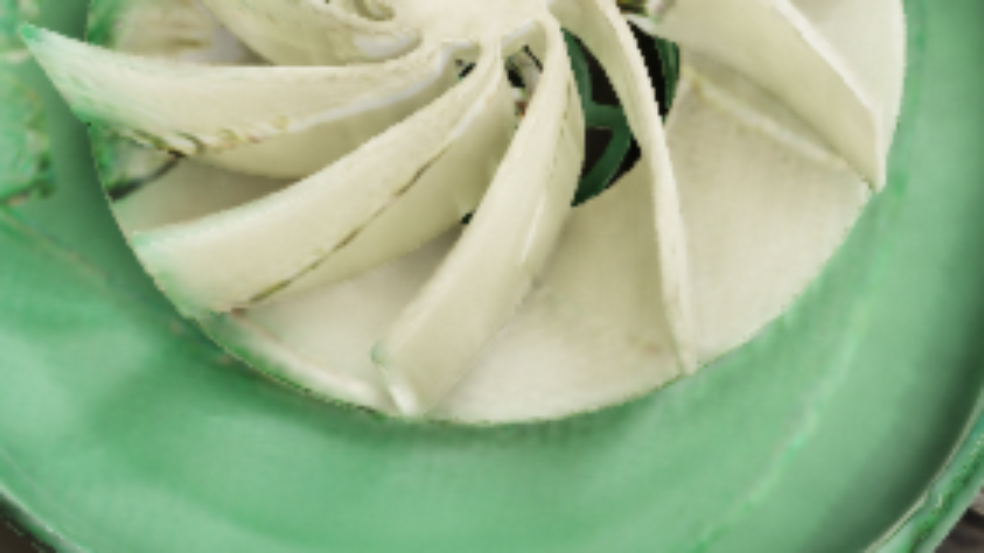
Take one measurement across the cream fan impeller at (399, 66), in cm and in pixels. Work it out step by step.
Physical size ~ 13.0 cm
Edge pixels: (42, 66), (902, 66)
Size in pixels = 902 - 42 = 860 px
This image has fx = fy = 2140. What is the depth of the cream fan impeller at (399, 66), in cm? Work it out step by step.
Distance = focal length * physical size / size in pixels = 2140 * 13.0 / 860 = 32.3 cm
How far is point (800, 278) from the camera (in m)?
0.32
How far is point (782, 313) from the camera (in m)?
0.33
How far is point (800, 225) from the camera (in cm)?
32.2
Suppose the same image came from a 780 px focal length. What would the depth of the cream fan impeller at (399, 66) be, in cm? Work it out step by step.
Distance = focal length * physical size / size in pixels = 780 * 13.0 / 860 = 11.8 cm
